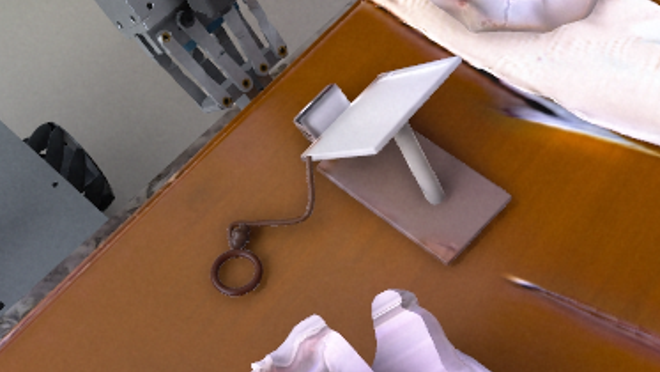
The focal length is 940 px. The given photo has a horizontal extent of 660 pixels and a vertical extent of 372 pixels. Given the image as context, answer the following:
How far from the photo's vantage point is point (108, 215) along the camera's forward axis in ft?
5.551

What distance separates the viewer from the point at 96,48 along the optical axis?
1.926 meters

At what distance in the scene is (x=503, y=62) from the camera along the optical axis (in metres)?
0.559

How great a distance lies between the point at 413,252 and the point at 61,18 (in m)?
1.650

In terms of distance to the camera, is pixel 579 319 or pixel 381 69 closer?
pixel 579 319

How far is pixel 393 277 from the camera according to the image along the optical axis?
1.609 ft

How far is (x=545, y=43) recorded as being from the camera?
22.36 inches

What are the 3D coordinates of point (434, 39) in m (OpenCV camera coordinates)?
(0.064, -0.090, 0.579)

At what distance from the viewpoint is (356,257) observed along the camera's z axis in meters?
0.498

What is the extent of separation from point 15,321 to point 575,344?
2.494 feet

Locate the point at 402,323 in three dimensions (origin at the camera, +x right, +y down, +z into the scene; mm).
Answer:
(31, 59, 407)

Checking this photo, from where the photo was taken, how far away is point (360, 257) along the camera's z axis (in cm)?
49.8

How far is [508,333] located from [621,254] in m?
0.077

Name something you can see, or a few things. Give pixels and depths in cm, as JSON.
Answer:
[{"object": "dark brown ring strap", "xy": [243, 236], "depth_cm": 50.0}, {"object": "phone stand", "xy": [418, 190], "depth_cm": 51.4}]

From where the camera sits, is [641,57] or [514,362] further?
[641,57]

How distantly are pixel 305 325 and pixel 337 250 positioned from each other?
0.351 ft

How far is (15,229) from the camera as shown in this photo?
1.296 m

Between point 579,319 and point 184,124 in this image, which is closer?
point 579,319
